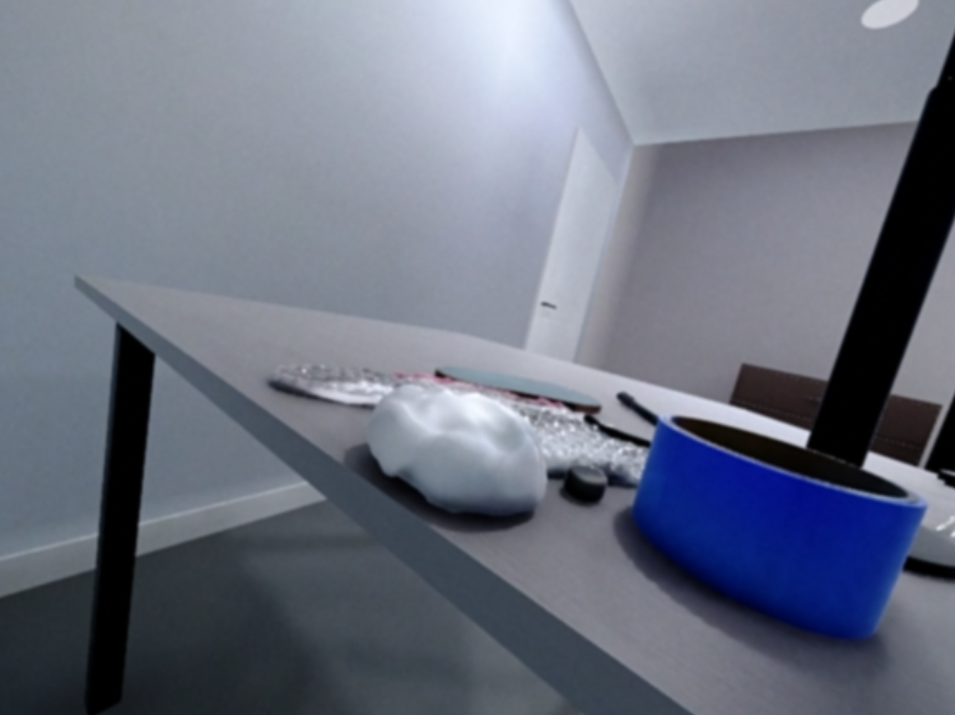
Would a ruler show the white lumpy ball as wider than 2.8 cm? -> yes
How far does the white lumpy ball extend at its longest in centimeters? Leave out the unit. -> 7.2
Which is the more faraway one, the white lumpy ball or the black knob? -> black knob
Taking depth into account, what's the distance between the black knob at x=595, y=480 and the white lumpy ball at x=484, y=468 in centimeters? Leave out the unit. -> 6.3
